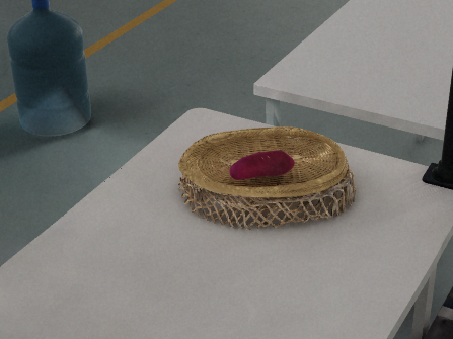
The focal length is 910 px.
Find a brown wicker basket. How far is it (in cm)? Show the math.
Location: (202, 168)
Edge pixels: (178, 184), (351, 170)
Span in pixels = sqrt((351 - 178)^2 + (184 - 170)^2) = 174 px
Real span: about 30.5 cm
Depth = focal length * real span / span in pixels = 910 * 30.5 / 174 = 159.5 cm
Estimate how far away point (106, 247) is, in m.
1.518
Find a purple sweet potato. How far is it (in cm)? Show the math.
Location: (277, 163)
Edge pixels: (230, 168), (294, 161)
Span in pixels = sqrt((294 - 230)^2 + (168 - 161)^2) = 64 px
Real span: about 11.0 cm
Depth = focal length * real span / span in pixels = 910 * 11.0 / 64 = 156.4 cm
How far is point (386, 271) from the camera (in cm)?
143.3
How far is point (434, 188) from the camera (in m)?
1.621
